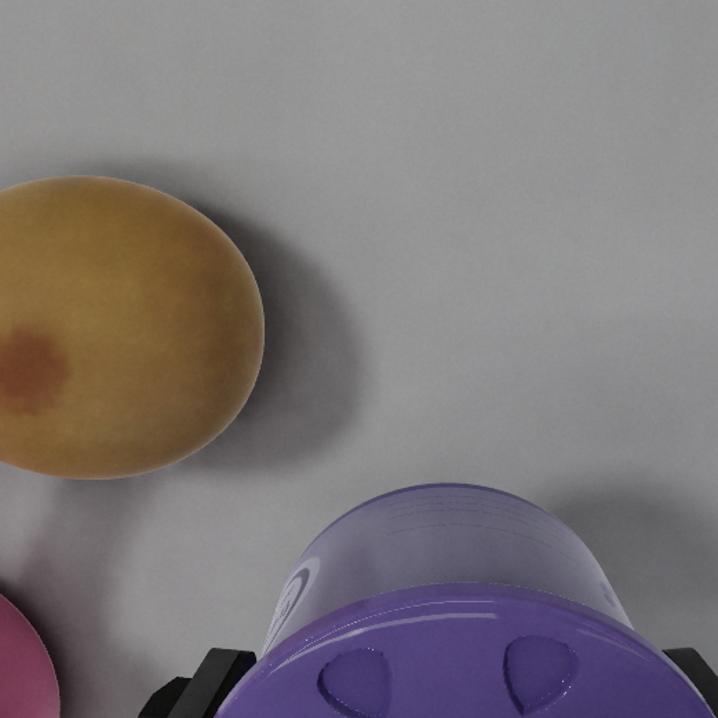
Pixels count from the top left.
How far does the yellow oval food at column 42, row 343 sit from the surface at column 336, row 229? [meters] 0.075
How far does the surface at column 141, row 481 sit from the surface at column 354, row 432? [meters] 0.056
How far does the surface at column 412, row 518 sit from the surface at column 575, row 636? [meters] 0.041
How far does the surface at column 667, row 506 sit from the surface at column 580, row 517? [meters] 0.022
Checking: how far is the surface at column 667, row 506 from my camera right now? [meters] 0.234
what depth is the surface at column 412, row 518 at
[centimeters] 15.4
